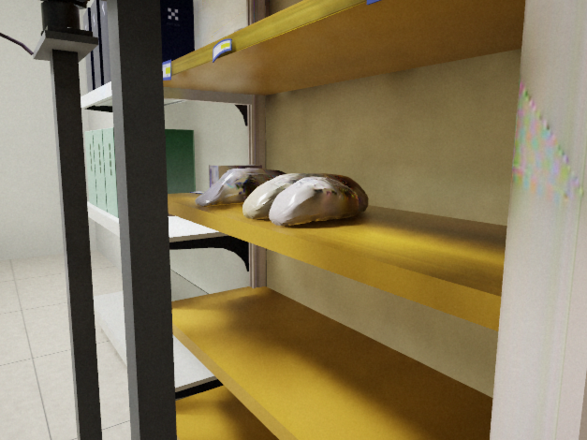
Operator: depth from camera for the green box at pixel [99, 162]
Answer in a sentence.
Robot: Along the camera's viewing axis, the green box at pixel [99, 162] is 156.2 cm out.
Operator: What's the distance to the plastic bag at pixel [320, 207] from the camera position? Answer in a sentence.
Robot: Measured from the camera, the plastic bag at pixel [320, 207] is 64.2 cm away.
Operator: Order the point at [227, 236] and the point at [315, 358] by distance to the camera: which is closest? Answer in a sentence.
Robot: Between the point at [227, 236] and the point at [315, 358], the one more in the foreground is the point at [315, 358].
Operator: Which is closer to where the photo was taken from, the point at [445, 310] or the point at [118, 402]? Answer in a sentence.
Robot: Of the point at [445, 310] and the point at [118, 402], the lower depth value goes to the point at [445, 310].
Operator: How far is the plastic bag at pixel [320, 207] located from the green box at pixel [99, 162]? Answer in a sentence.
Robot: The straight-line distance between the plastic bag at pixel [320, 207] and the green box at pixel [99, 162] is 118.7 cm.
